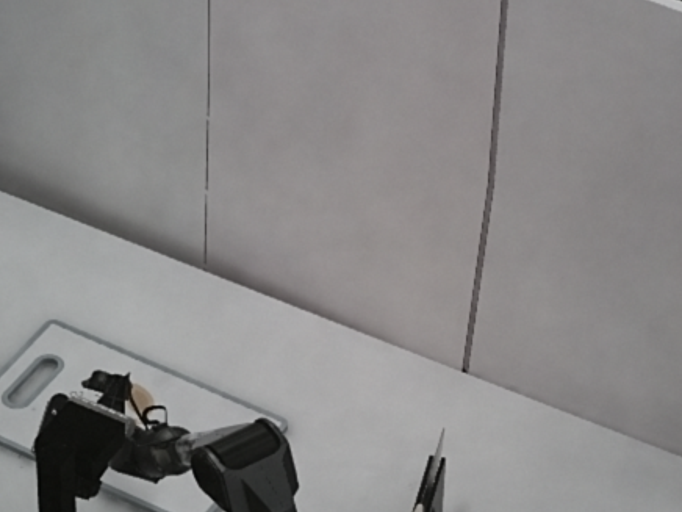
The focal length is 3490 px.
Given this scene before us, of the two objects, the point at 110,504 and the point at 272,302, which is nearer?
the point at 110,504

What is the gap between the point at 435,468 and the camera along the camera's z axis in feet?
13.991

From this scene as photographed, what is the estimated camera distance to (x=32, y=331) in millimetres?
4568

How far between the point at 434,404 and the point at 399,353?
10.5 centimetres

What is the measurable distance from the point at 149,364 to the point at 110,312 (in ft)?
0.404

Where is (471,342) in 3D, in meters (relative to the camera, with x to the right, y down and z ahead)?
(0.170, 0.112, 4.536)

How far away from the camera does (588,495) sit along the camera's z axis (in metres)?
4.371

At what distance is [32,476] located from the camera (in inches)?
172.03

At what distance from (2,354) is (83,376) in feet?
0.392

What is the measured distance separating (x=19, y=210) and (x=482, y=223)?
0.709m

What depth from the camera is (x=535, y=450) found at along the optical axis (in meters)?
4.429

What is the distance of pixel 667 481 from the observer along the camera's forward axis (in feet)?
14.415

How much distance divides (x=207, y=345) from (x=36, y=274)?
0.868 ft

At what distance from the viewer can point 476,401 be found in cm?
449.2

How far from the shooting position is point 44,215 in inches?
186.59

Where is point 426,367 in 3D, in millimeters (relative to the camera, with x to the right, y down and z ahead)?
(111, 144, 4537)

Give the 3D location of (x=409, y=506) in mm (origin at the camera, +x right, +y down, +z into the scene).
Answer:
(85, 312, 4349)

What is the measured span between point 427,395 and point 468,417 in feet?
0.212

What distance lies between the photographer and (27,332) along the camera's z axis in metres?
4.565
